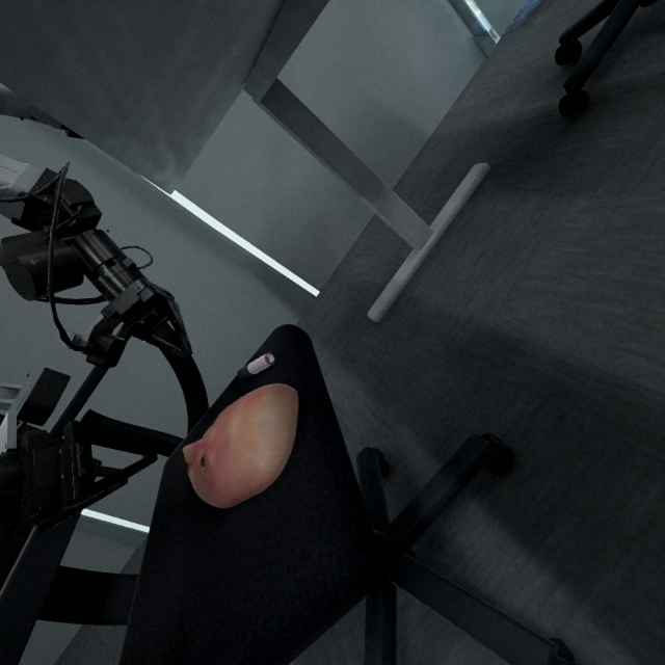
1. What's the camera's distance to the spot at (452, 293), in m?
1.165
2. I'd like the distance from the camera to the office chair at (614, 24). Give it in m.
1.037
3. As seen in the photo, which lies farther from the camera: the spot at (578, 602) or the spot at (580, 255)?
spot at (580, 255)
